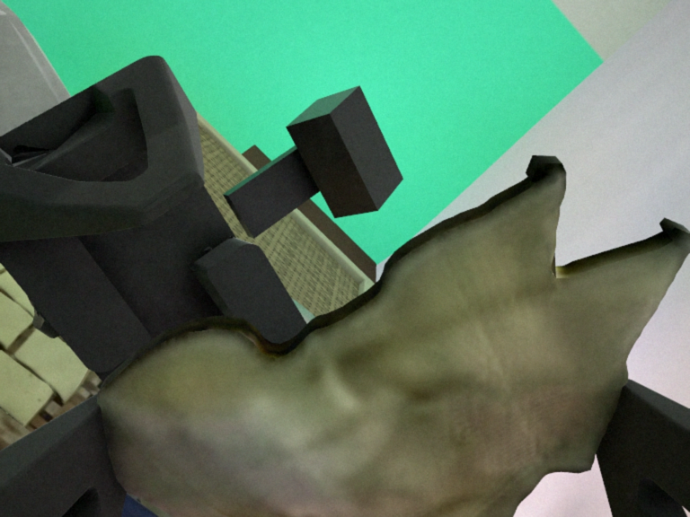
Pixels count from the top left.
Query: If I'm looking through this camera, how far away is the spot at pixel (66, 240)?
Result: ~18.4 cm
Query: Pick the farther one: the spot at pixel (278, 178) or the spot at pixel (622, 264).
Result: The spot at pixel (278, 178)
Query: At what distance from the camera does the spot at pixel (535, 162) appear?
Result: ~8.1 cm
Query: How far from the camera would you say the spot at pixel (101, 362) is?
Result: ~19.4 cm
